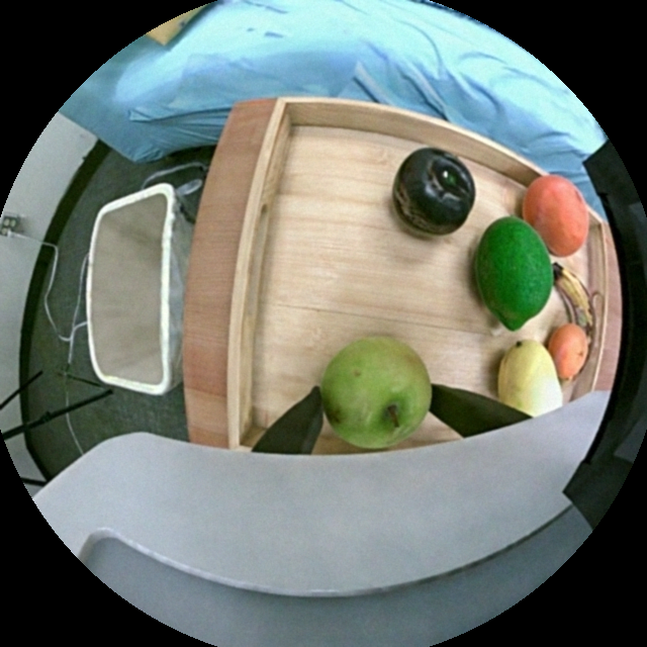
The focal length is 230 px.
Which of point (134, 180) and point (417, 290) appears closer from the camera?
point (417, 290)

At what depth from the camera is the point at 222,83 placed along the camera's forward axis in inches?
9.71

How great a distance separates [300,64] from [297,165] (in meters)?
0.32

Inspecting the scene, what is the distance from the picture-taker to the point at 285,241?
17.0cm

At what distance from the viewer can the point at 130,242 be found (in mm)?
358

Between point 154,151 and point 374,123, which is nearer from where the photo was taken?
point 374,123

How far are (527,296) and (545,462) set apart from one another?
12.8 cm

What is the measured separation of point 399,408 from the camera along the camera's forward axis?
11.6 centimetres

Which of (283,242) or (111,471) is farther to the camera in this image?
(283,242)

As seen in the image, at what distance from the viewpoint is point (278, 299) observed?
174 mm

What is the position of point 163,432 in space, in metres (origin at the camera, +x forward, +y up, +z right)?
(0.716, -0.436, -0.643)

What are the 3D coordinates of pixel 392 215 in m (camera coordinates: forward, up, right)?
(0.167, 0.085, 0.055)

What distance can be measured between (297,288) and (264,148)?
11.1 centimetres

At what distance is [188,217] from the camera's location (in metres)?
0.30

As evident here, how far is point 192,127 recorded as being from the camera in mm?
358

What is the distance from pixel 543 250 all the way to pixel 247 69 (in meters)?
0.51

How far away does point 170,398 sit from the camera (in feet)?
2.30
